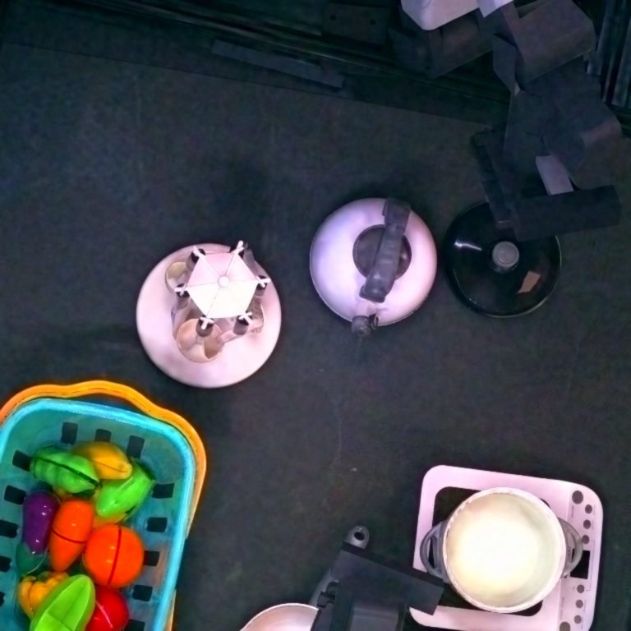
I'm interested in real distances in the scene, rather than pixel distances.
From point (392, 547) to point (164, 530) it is 0.2 metres.
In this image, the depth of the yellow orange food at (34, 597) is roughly 1.7 metres.
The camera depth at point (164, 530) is 1.8 metres.
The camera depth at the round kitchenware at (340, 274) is 1.8 metres.
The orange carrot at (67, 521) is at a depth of 1.7 metres.
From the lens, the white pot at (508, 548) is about 1.8 metres away.
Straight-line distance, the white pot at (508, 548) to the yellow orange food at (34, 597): 0.4 metres.
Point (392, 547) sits 1.8 metres from the camera.
